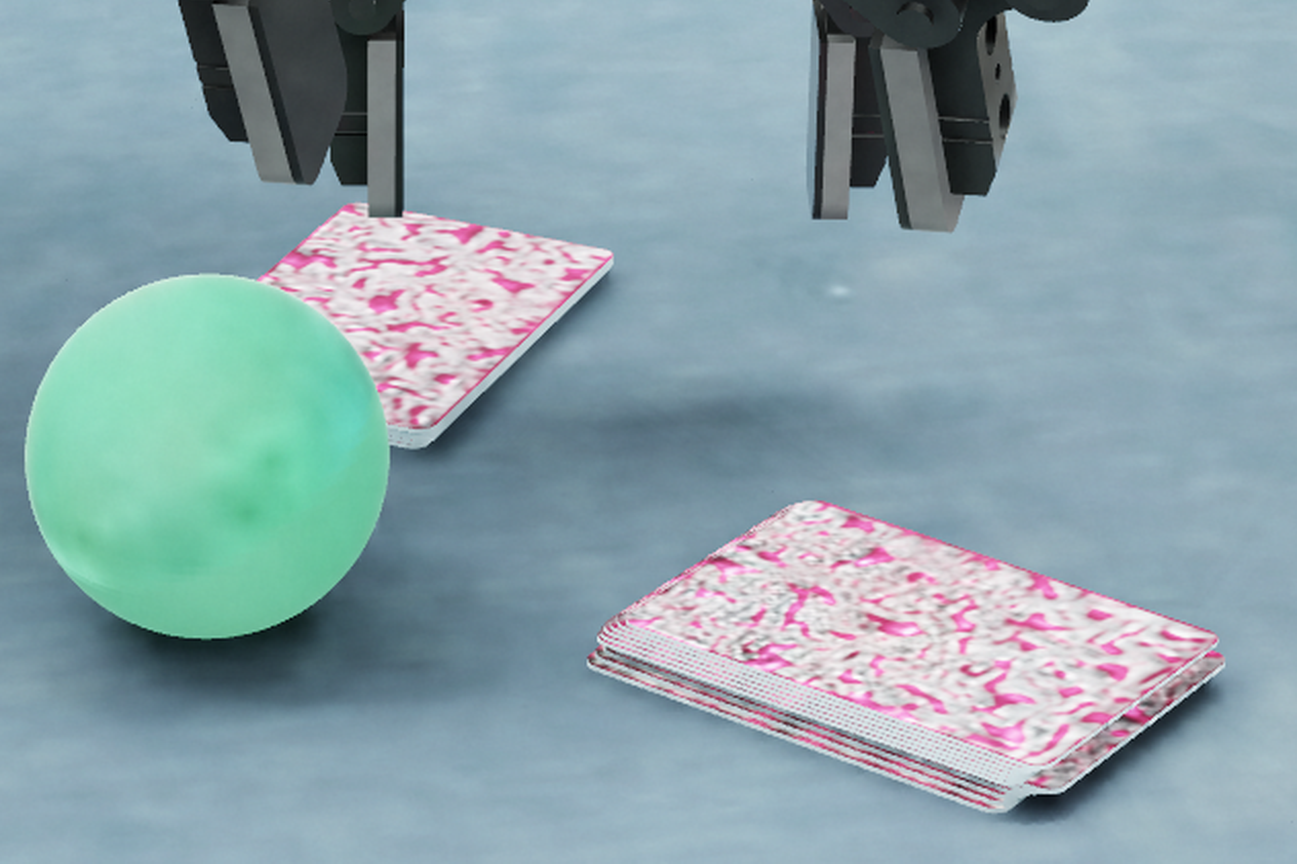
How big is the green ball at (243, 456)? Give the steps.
Physical size ≈ 6.3 cm
Endpoints: (24, 456), (389, 456)
Apparent size = 389 − 24 = 365 px
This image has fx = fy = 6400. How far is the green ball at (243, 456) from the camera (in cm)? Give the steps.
Distance from the camera = focal length × physical size ÷ apparent size = 6400 × 6.3 ÷ 365 = 110.5 cm
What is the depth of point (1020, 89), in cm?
135.5
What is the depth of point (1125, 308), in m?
1.254
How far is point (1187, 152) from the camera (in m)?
1.325
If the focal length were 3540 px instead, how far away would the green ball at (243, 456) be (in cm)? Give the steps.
Distance from the camera = focal length × physical size ÷ apparent size = 3540 × 6.3 ÷ 365 = 61.1 cm
